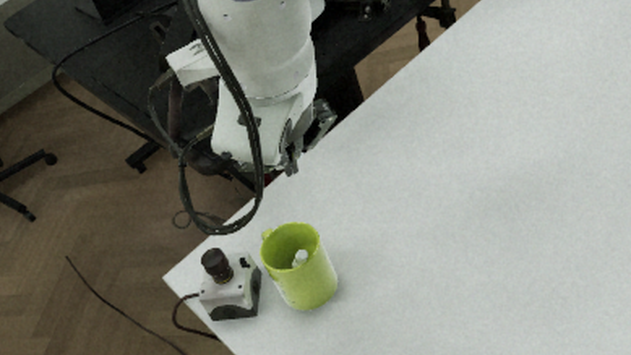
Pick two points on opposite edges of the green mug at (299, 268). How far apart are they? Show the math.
Physical size ~ 12.5 cm
Edges: (280, 225), (316, 307)
Size in the image = sqrt((316 - 280)**2 + (307 - 225)**2) = 90 px
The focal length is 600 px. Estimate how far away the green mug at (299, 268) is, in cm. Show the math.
Distance from the camera = focal length * physical size / size in the image = 600 * 12.5 / 90 = 83.3 cm
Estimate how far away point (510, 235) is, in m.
0.80
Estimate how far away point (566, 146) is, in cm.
87.0
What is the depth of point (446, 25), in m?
1.24
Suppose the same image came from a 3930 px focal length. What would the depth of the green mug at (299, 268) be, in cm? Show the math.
Distance from the camera = focal length * physical size / size in the image = 3930 * 12.5 / 90 = 545.8 cm
